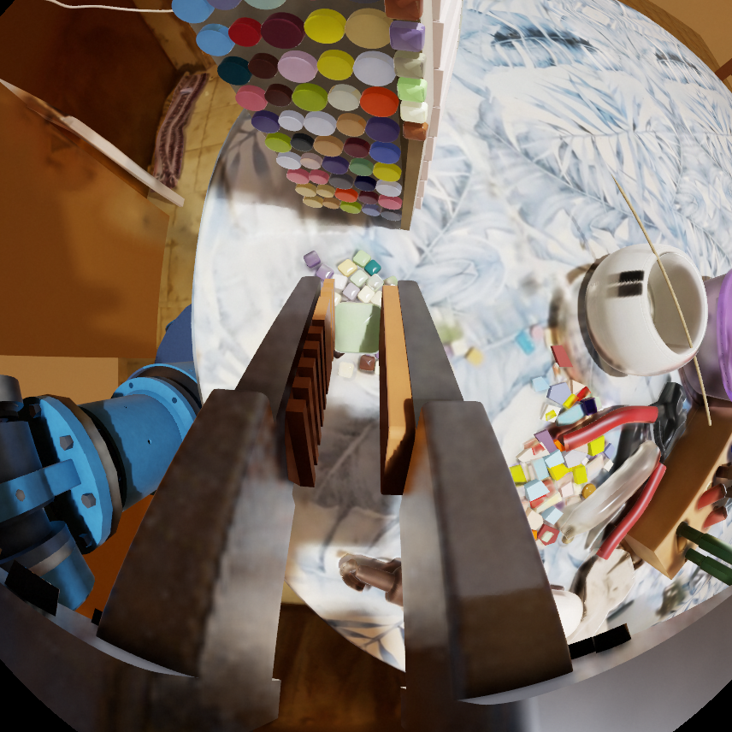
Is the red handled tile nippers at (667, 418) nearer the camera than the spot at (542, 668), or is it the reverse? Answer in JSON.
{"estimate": "spot at (542, 668)"}
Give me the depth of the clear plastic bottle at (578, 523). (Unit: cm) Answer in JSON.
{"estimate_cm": 24.4}
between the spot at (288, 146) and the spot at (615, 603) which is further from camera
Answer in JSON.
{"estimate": "spot at (615, 603)"}
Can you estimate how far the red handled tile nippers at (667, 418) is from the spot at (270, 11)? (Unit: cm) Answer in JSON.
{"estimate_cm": 42.0}
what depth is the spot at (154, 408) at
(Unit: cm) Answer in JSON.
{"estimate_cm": 28.7}
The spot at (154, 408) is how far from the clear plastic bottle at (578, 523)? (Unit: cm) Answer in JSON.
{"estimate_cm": 41.0}
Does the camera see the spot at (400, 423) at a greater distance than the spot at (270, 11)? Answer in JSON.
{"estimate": false}
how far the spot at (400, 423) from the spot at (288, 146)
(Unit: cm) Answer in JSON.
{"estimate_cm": 17.9}
